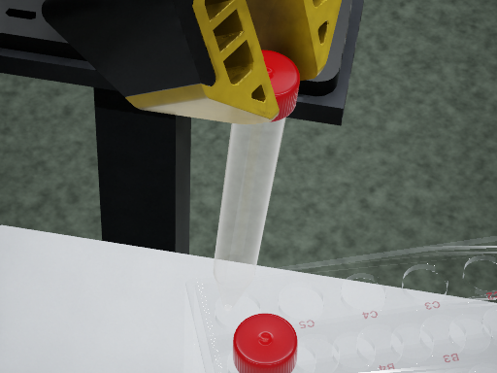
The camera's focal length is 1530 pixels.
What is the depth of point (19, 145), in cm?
150.7
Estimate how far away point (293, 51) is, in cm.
46.3
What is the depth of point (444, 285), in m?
1.413
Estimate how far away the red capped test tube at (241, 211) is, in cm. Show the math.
Real size ≈ 1.5 cm
Endpoints: (221, 207), (265, 216)
Apparent size = √((265 - 221)² + (216 - 207)²) = 45 px
Depth = focal length × real size / apparent size = 1530 × 1.5 / 45 = 51.0 cm
